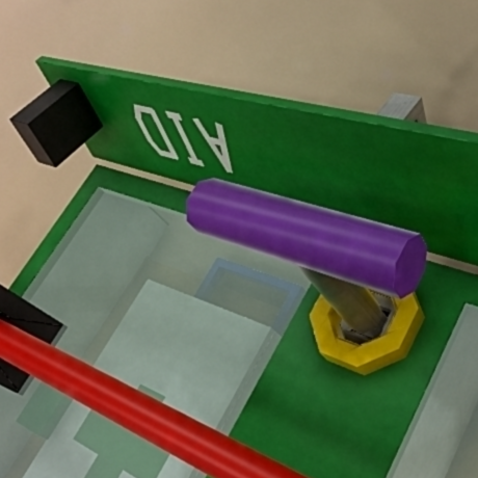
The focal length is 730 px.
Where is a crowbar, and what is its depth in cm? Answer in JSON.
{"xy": [85, 387], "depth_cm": 22.2}
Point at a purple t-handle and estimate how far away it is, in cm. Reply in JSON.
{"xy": [390, 260], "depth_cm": 16.7}
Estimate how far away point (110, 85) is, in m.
0.276
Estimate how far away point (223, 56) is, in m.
0.421
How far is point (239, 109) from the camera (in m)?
0.240
